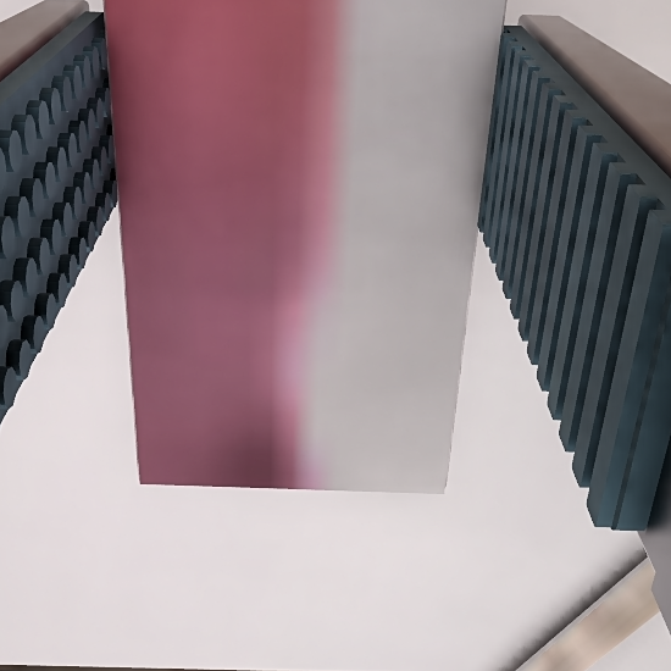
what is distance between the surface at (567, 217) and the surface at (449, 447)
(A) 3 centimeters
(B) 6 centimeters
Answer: (B) 6 centimeters
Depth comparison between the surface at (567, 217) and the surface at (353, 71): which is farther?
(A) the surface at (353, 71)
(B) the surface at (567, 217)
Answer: (A) the surface at (353, 71)
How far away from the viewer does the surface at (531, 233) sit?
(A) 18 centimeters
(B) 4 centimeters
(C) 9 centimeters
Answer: (C) 9 centimeters
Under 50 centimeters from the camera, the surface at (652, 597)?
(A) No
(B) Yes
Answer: (B) Yes
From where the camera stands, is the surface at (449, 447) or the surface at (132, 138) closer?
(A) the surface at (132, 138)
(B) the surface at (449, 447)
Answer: (A) the surface at (132, 138)
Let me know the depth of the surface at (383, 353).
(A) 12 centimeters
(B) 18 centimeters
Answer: (A) 12 centimeters
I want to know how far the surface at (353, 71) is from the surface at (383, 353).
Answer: 4 centimeters.
